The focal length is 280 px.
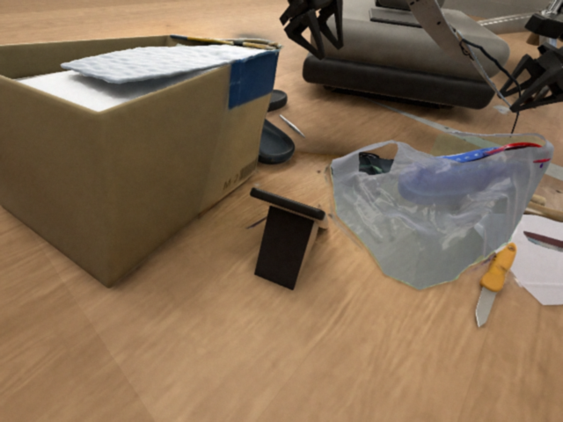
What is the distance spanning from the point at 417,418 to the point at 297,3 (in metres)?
0.597

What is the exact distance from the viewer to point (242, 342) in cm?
30.5

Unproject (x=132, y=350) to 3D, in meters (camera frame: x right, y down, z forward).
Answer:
(-0.156, 0.146, 0.291)

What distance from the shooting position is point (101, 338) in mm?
297

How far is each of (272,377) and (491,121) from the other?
868 mm

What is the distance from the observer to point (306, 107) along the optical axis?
73.8cm

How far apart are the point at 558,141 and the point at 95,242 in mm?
1024

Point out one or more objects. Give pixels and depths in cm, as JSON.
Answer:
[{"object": "yellow-handled knife", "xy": [491, 282], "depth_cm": 37.5}, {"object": "phone stand", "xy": [286, 229], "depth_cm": 32.8}, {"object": "translucent plastic bag", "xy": [419, 230], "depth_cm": 38.8}]

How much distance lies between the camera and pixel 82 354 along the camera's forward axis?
0.284 meters

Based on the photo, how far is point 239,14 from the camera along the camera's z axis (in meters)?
1.489

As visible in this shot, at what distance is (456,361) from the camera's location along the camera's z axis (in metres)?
0.308

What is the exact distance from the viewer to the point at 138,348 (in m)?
0.293

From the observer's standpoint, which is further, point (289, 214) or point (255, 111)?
point (255, 111)

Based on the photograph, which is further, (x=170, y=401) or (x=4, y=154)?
(x=4, y=154)

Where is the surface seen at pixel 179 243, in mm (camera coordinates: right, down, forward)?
(-144, 45, 393)

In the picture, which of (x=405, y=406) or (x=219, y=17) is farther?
(x=219, y=17)

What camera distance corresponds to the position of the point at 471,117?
2.552ft

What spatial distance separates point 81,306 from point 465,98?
2.894ft
